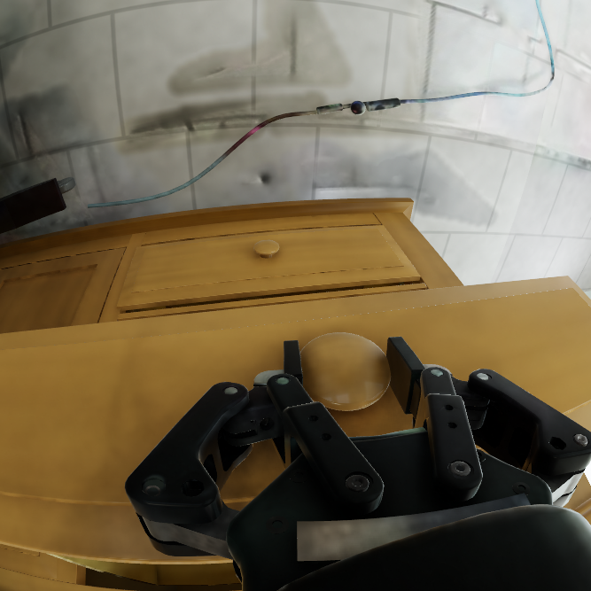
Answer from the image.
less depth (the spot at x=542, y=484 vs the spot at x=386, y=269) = spot at x=542, y=484
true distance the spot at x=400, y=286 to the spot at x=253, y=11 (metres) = 0.618
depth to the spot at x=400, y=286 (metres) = 0.584
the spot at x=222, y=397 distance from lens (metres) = 0.110
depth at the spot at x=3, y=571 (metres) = 0.195
